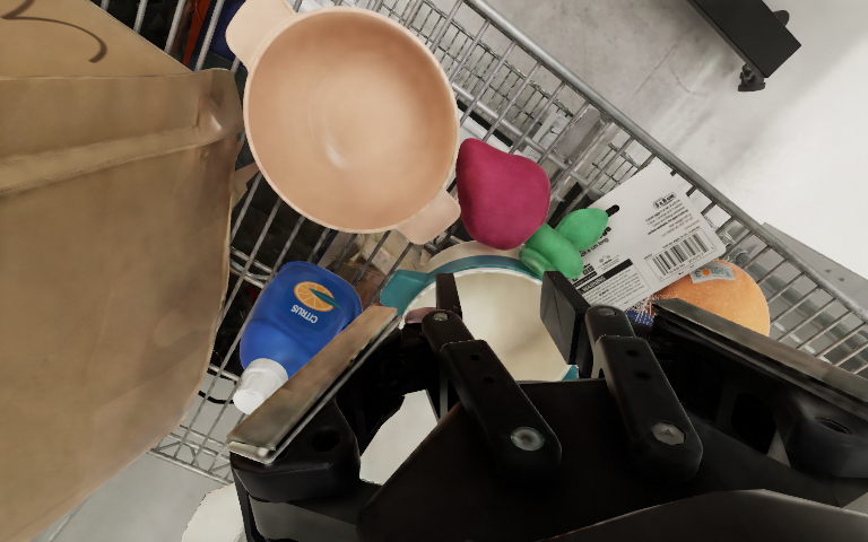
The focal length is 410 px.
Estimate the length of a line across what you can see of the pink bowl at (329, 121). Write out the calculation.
Real size ~ 12.1 cm
Opposite edges: (342, 5), (344, 232)
Size in the image = sqrt((344 - 342)**2 + (232 - 5)**2) = 227 px
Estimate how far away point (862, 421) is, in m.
0.084
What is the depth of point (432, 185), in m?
0.260
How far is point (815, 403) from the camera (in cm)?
8.9
